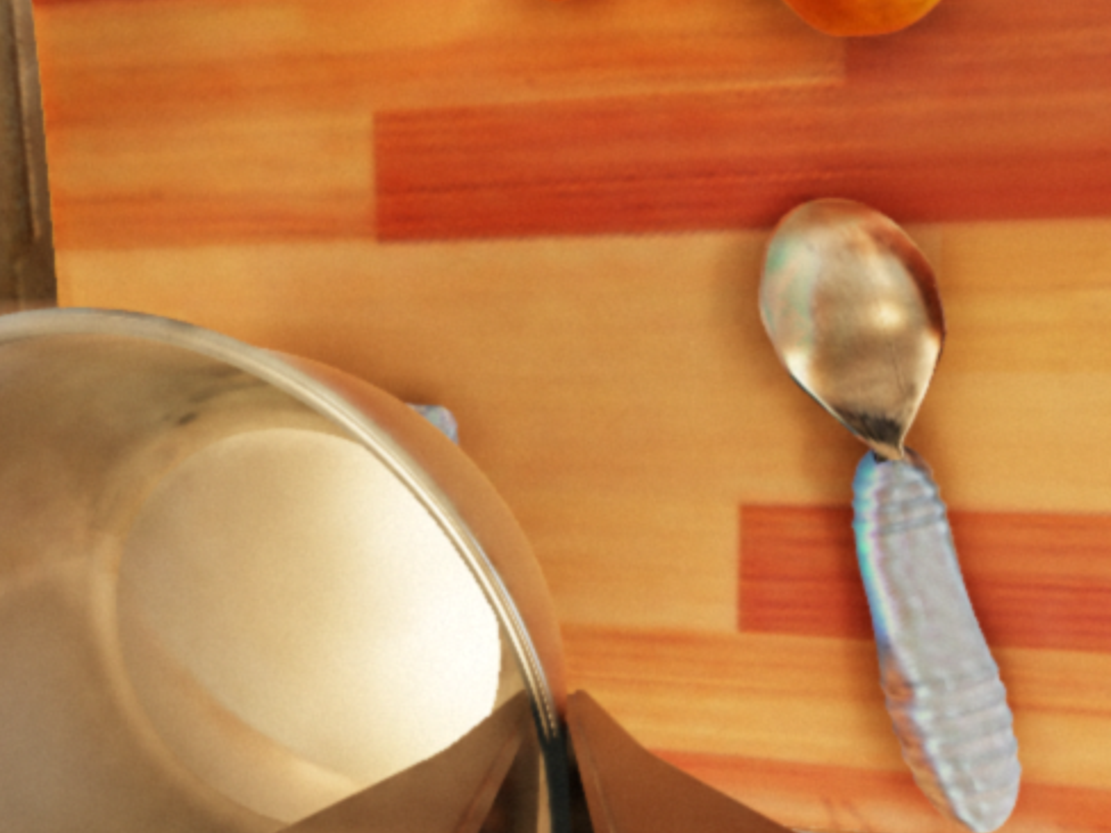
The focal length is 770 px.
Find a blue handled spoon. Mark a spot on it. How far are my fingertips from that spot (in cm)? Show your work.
Where the fingertips would meet: at (551, 715), depth: about 10.7 cm
Blue handled spoon: at (820, 308), depth: about 14.7 cm
Forward = object depth - fingertip depth = 14.7 - 10.7 = 4.0 cm
Right of the fingertips: about 5.1 cm
Down from the fingertips: about -6.2 cm
Distance = sqrt(forward^2 + right^2 + down^2) = sqrt(4.0^2 + 5.1^2 + (-6.2)^2) = 9.0 cm
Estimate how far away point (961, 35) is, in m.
0.152
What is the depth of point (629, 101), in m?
0.165
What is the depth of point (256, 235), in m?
0.183
